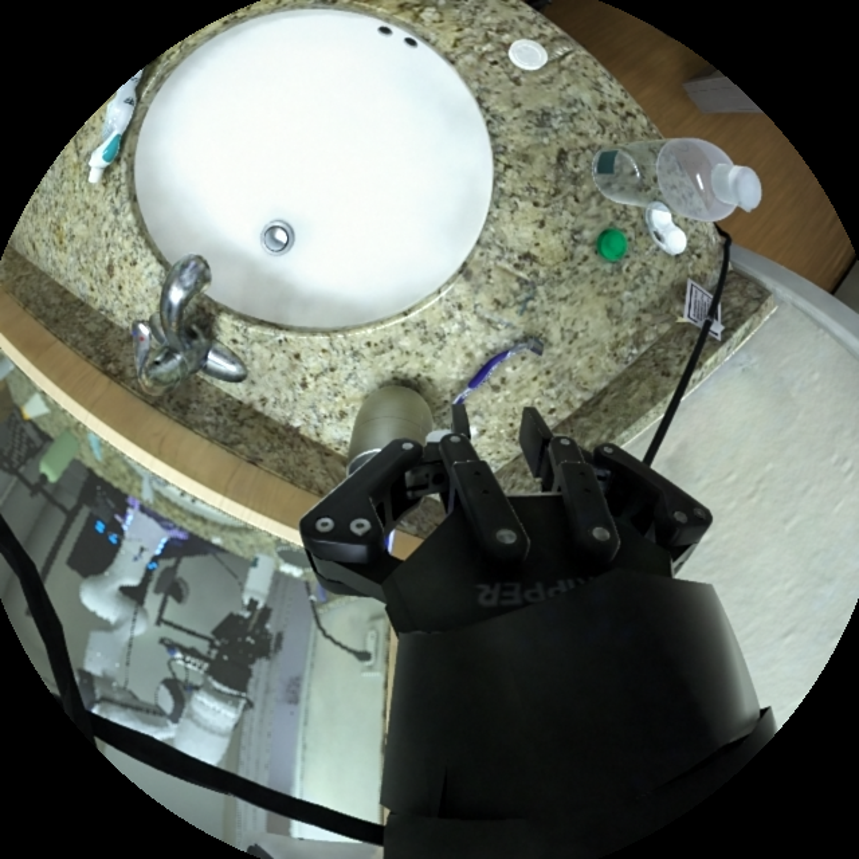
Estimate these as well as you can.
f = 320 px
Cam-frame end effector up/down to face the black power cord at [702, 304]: up
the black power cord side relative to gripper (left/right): right
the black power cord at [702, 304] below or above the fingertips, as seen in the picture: above
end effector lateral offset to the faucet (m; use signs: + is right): -0.293
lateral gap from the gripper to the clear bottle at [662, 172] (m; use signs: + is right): +0.107
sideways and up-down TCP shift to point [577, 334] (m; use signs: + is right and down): +0.120, -0.022
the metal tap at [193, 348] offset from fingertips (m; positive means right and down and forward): -0.293, -0.026, +0.121
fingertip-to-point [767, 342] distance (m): 0.325
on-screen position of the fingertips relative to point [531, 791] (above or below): above
